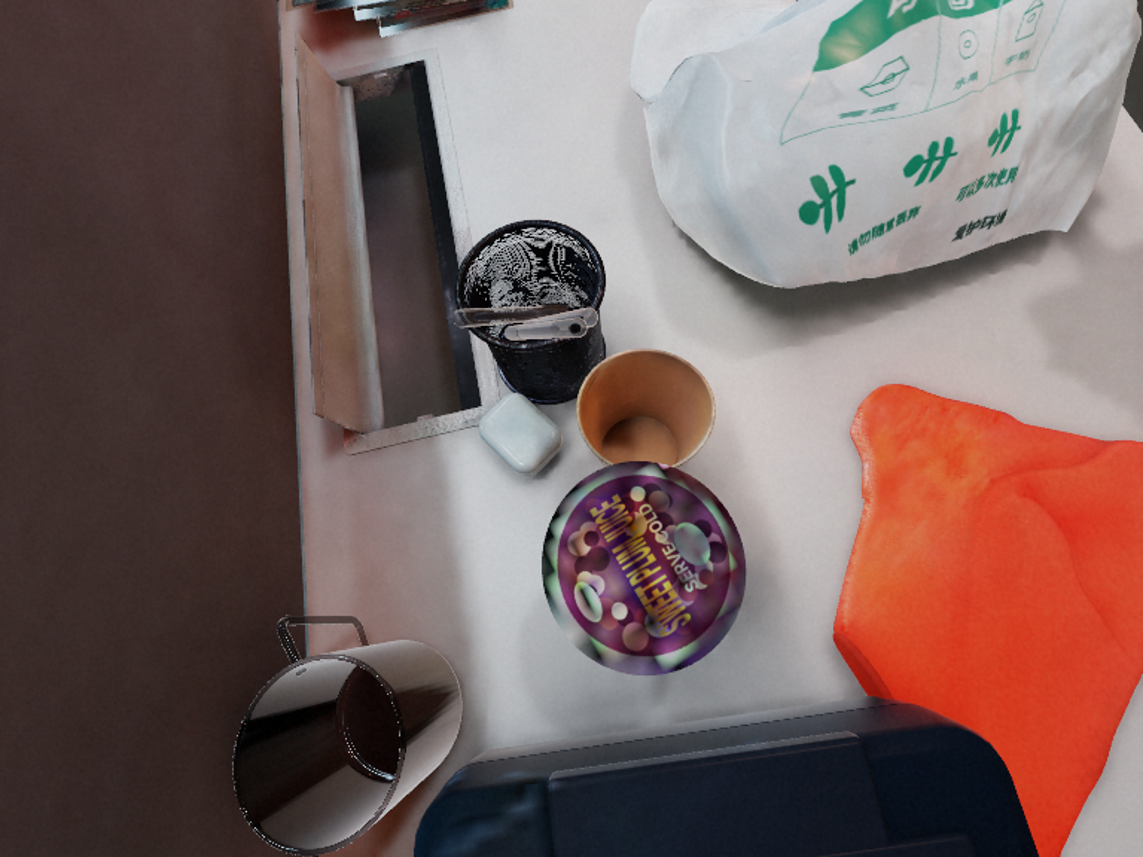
(1) How wide must the gripper open to fit around the purple container at (630, 530)?
Options: 45 mm | 94 mm
Solution: 94 mm
(2) Width of the small case at (506, 433) please.
Options: 32 mm | 55 mm | 93 mm
Solution: 55 mm
(3) How much distance separates the camera from the small case at (506, 433)?
Options: 370 mm | 776 mm
Solution: 370 mm
